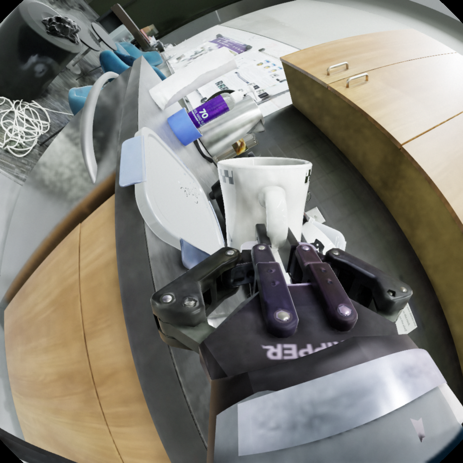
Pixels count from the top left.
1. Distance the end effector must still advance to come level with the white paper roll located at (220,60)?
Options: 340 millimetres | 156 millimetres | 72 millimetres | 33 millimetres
340 millimetres
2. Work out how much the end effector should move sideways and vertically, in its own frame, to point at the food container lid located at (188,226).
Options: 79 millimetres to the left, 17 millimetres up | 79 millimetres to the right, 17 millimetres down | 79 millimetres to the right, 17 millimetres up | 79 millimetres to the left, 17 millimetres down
79 millimetres to the left, 17 millimetres down
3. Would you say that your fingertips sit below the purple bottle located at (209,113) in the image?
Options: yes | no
yes
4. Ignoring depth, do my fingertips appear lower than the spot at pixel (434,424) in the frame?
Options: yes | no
no
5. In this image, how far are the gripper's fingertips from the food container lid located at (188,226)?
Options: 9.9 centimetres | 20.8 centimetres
9.9 centimetres
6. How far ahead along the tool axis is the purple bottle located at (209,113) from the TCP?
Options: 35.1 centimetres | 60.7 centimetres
35.1 centimetres
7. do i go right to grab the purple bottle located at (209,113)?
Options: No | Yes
No
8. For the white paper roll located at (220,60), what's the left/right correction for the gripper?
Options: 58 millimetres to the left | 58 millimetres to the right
58 millimetres to the left
